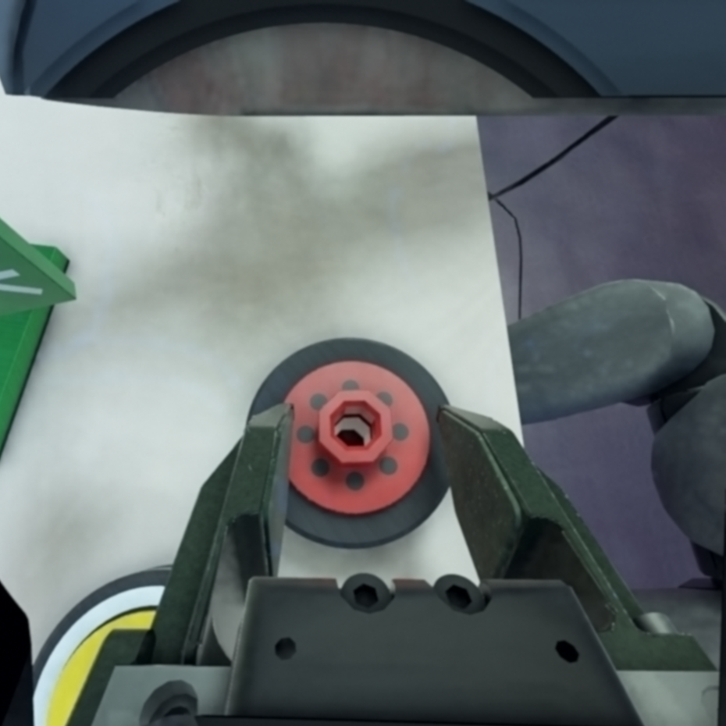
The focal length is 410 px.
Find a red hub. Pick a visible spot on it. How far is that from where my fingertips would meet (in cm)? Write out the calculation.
Where the fingertips would meet: pixel (365, 410), depth ≈ 12.4 cm
Red hub: pixel (318, 446), depth ≈ 13.0 cm
Ahead = object depth - fingertip depth = 13.0 - 12.4 = 0.6 cm
Right of the fingertips ≈ -1.4 cm
Down from the fingertips ≈ 1.2 cm
Straight-line distance = √(ahead² + right² + down²) = √(0.6² + (-1.4)² + 1.2²) = 1.9 cm
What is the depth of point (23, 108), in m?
0.202
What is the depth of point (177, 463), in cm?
15.4
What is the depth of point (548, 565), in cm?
7.4
